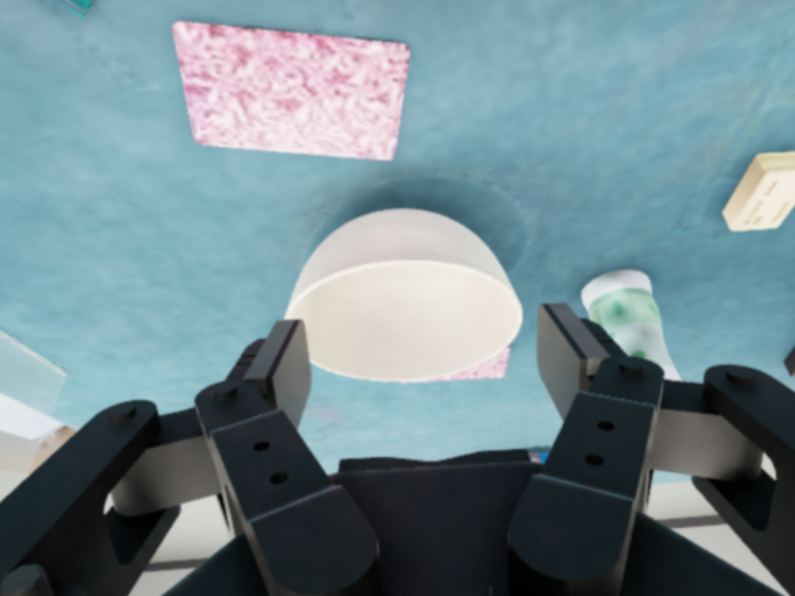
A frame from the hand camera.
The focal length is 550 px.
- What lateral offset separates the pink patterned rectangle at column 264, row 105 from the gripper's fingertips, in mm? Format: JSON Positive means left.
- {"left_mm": 61}
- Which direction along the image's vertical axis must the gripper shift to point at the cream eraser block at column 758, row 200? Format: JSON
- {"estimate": "up"}
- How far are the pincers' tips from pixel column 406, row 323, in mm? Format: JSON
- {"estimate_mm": 170}
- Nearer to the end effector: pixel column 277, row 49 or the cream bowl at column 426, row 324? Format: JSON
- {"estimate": "pixel column 277, row 49"}
